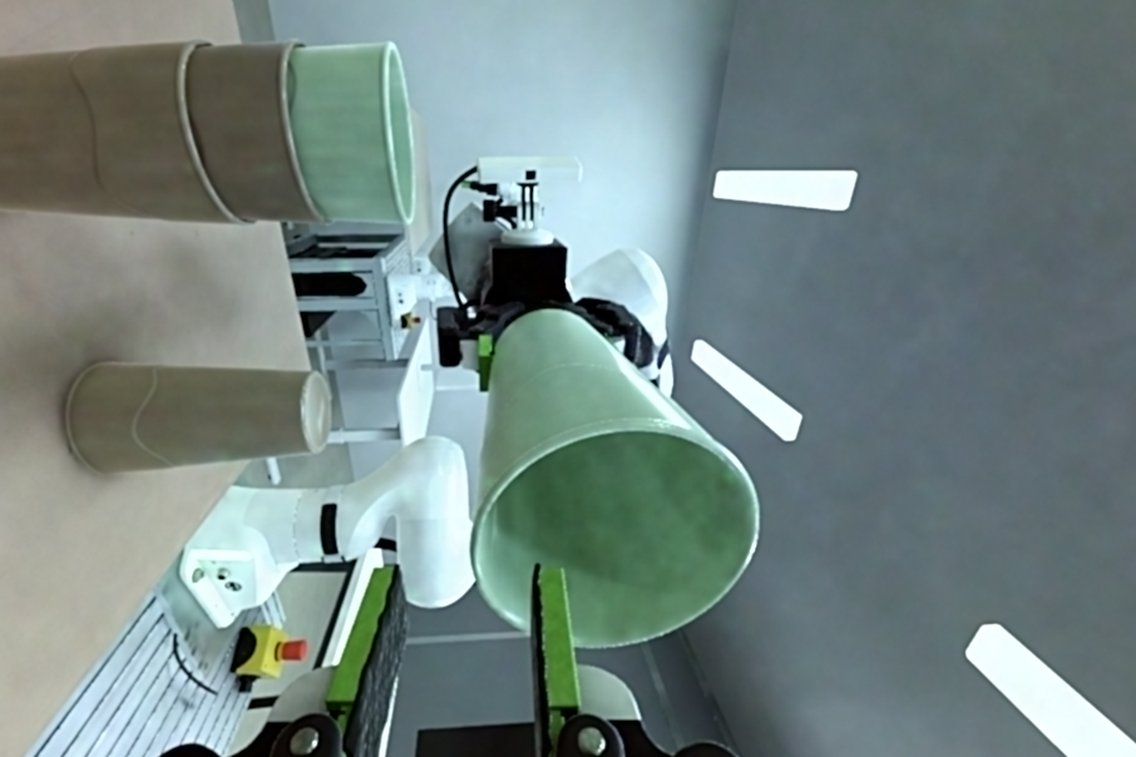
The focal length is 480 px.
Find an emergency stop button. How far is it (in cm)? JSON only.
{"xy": [257, 653], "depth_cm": 79.2}
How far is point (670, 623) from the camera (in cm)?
16.4
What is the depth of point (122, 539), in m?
0.39
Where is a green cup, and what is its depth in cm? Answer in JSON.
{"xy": [630, 533], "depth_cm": 20.1}
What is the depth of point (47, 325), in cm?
32.4
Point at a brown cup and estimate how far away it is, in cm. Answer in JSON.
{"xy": [64, 109], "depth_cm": 22.3}
